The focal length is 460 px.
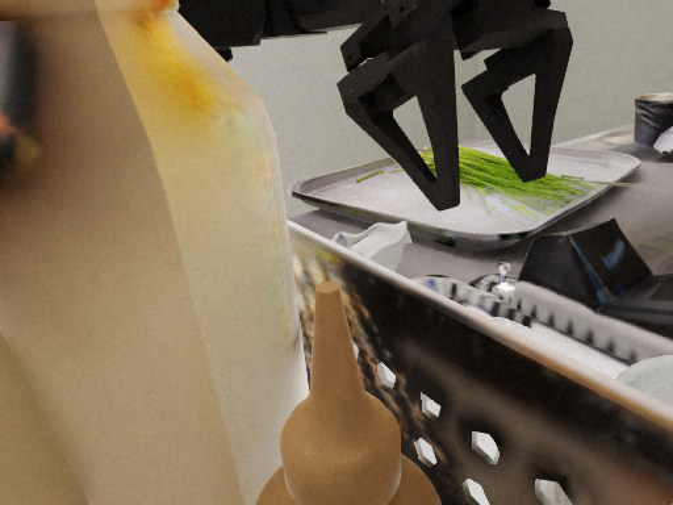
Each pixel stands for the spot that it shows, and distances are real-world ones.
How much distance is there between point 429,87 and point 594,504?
0.546 feet

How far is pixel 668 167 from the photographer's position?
0.72 m

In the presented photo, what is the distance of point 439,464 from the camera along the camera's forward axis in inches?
5.19

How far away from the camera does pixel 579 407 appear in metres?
0.09

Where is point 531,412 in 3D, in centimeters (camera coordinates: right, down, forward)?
(4.3, 3.5, 10.2)

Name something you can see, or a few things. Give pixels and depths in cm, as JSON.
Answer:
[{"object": "black tape dispenser", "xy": [618, 301], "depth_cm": 26.3}]

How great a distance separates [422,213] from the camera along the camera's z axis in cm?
59.8

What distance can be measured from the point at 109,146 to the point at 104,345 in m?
0.04

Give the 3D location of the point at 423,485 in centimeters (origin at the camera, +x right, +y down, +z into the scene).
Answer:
(1.9, 5.0, 10.0)

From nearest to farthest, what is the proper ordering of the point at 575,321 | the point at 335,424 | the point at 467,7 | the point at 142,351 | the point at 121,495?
1. the point at 335,424
2. the point at 142,351
3. the point at 121,495
4. the point at 467,7
5. the point at 575,321

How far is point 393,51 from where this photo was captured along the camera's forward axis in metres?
0.22

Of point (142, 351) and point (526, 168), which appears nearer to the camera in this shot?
point (142, 351)

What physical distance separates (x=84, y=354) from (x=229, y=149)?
5.6 cm

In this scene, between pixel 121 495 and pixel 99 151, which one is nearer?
pixel 99 151

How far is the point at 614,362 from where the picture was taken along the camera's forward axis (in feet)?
0.83

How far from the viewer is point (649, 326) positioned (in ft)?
0.78

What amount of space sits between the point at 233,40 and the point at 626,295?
1.986 feet

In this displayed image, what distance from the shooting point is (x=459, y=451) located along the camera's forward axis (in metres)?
0.12
